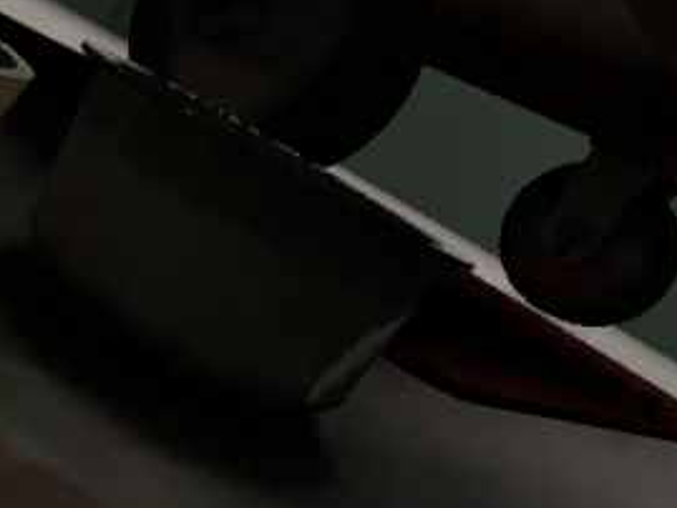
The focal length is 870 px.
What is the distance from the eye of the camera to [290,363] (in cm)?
15.4

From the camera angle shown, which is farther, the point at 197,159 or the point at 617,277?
the point at 617,277

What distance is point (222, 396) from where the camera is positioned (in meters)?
0.156

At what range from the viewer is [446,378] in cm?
29.5

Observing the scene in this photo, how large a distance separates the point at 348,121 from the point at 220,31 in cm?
5.8

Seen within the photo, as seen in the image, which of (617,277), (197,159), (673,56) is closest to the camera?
(197,159)

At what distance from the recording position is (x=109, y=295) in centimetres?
14.7

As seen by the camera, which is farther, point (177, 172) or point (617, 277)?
point (617, 277)

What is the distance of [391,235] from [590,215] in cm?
56.2

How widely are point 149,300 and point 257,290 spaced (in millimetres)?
19

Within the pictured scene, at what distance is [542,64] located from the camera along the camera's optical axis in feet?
2.768

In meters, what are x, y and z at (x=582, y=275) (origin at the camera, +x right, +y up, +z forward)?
(0.178, -0.015, 0.697)

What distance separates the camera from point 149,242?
145 millimetres

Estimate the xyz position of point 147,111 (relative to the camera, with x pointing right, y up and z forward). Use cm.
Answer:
(-3.3, 2.5, 14.6)

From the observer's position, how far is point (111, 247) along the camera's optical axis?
0.147 meters

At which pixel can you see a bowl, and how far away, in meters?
(283, 242), 0.145 meters

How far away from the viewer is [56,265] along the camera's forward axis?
15.3cm

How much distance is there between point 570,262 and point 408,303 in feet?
1.767
